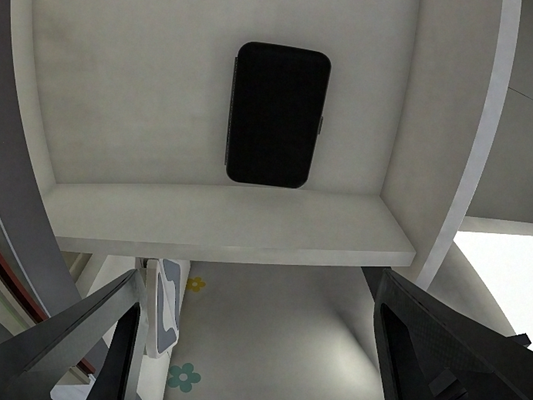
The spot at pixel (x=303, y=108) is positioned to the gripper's right.
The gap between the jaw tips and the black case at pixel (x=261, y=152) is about 13.4 cm.
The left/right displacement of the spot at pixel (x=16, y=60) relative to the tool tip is 19.2 cm to the left.
